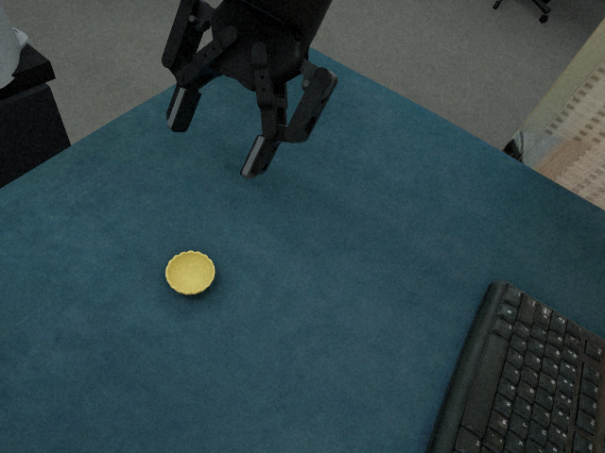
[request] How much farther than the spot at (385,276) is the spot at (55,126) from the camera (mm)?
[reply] about 102 mm
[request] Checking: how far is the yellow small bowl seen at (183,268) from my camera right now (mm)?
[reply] about 415 mm
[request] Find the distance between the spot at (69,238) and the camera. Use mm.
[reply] about 412 mm
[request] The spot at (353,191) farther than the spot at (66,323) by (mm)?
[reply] about 168 mm
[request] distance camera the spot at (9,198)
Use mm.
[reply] about 422 mm
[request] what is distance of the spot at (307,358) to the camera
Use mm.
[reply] about 395 mm
